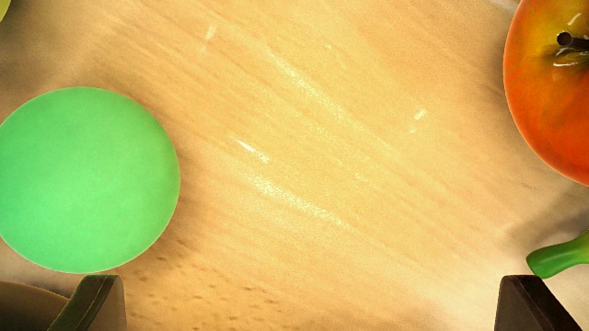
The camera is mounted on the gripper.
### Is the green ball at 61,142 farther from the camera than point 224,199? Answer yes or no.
No.

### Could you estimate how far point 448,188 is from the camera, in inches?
8.5

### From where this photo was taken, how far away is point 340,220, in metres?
0.220

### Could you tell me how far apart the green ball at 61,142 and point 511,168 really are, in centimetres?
15.5

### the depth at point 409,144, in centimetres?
21.0

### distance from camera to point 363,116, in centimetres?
20.7

